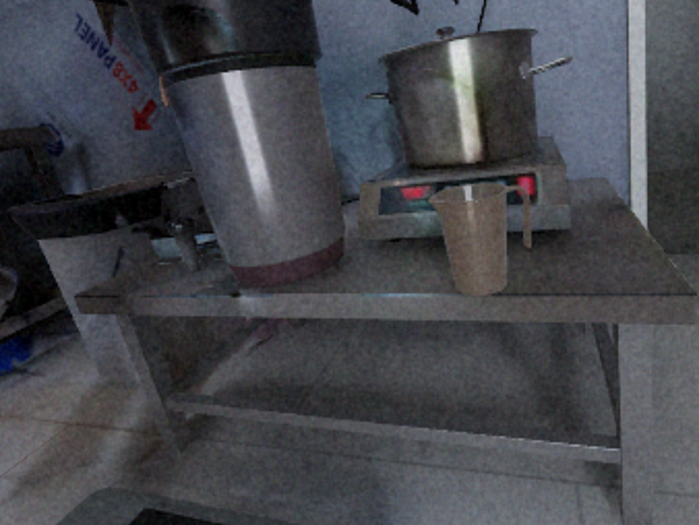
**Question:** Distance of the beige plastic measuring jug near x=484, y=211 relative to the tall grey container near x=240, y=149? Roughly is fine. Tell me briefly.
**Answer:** roughly 35 centimetres

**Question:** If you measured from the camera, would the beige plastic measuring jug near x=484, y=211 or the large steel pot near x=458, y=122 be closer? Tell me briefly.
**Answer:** That would be the beige plastic measuring jug.

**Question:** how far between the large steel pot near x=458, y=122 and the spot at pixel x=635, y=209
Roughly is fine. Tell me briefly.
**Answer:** Around 54 centimetres, point to point.

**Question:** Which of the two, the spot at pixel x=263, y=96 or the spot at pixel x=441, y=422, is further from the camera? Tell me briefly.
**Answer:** It would be the spot at pixel x=441, y=422.

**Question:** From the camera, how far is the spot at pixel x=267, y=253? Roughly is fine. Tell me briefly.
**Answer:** Estimated at 64 centimetres.

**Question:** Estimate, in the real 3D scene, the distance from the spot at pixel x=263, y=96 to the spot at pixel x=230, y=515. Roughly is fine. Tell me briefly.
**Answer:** 54 centimetres

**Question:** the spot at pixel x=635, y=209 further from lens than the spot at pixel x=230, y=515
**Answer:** Yes.

